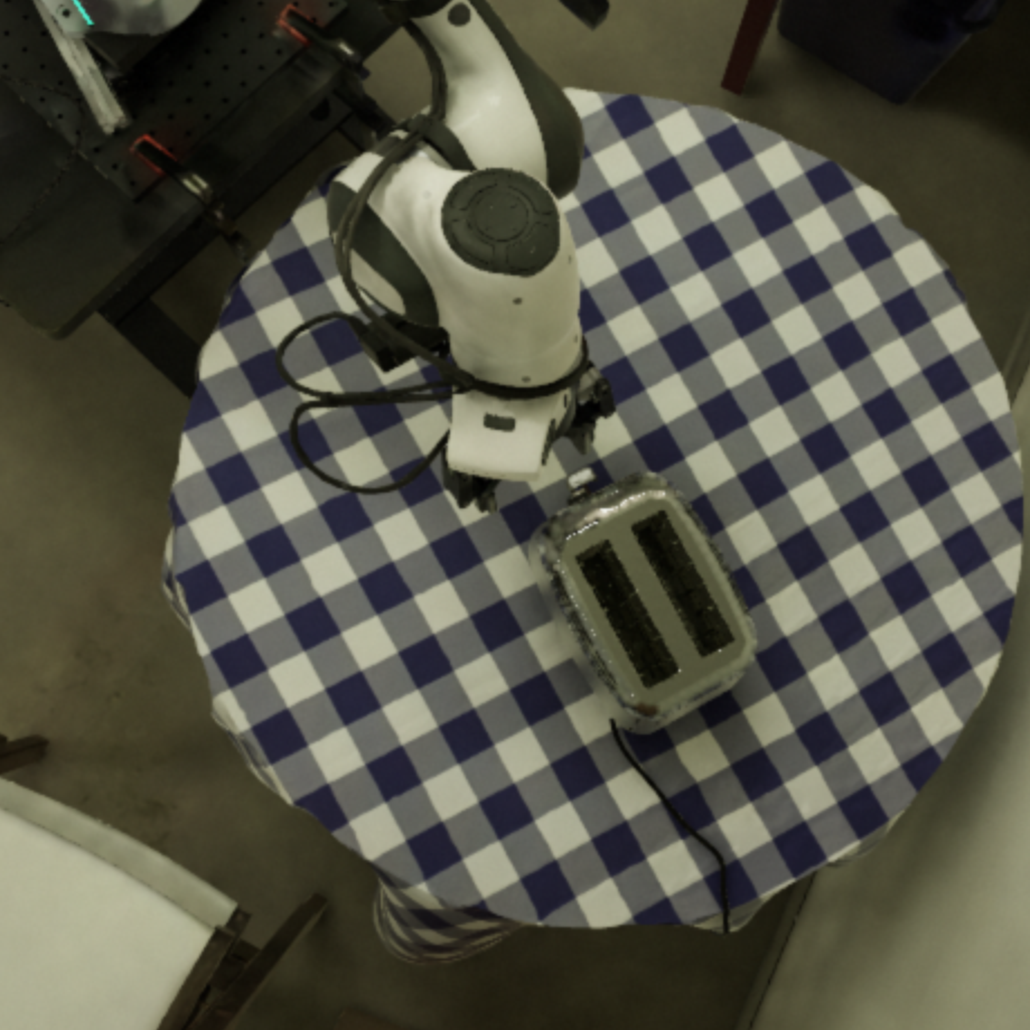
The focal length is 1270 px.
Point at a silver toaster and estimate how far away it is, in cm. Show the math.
Location: (645, 585)
Endpoints: (572, 472), (703, 704)
Size in the image = sqrt((703 - 572)^2 + (704 - 472)^2) = 266 px
True size: about 25.0 cm
Distance from the camera = focal length * true size / size in the image = 1270 * 25.0 / 266 = 119.4 cm
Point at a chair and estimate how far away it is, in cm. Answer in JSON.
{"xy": [19, 954], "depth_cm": 139.1}
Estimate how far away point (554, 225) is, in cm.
74.0
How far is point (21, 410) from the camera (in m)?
2.04
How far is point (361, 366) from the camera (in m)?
1.35
